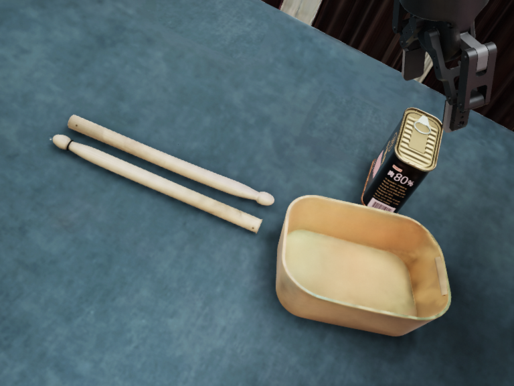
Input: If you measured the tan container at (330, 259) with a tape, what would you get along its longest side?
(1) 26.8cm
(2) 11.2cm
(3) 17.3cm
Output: 3
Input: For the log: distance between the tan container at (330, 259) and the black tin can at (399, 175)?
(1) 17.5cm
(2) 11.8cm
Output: 2
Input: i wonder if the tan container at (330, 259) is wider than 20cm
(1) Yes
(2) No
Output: 2
